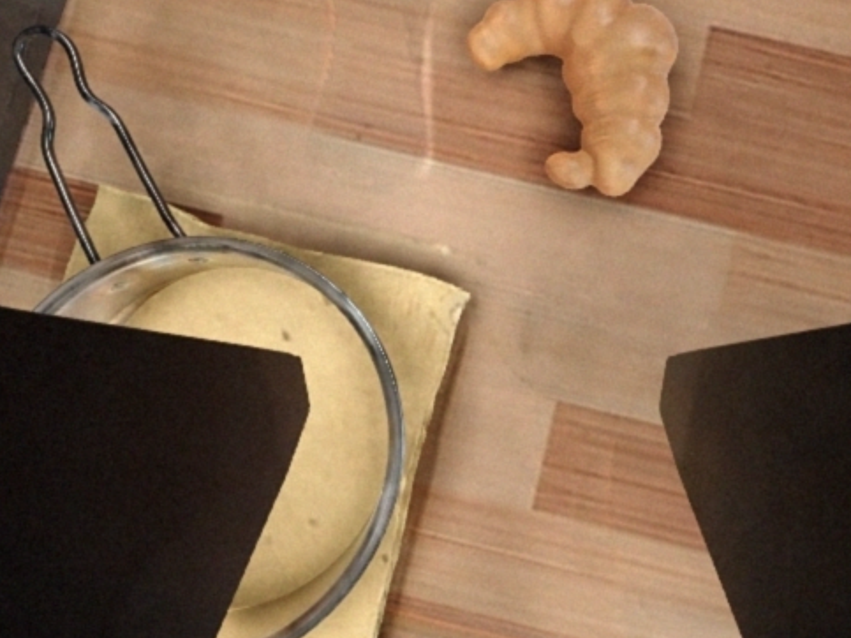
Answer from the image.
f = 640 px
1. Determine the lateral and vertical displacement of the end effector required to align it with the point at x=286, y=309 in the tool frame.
Left 5.6 cm, down 3.0 cm
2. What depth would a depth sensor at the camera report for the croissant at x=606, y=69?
16.7 cm
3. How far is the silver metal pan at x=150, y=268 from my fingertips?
10.1 cm
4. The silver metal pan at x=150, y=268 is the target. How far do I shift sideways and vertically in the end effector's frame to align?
Left 8.4 cm, down 1.2 cm
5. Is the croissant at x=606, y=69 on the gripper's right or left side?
Right
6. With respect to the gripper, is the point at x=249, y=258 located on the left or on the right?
Left
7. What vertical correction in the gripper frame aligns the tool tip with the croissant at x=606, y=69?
Up 3.0 cm
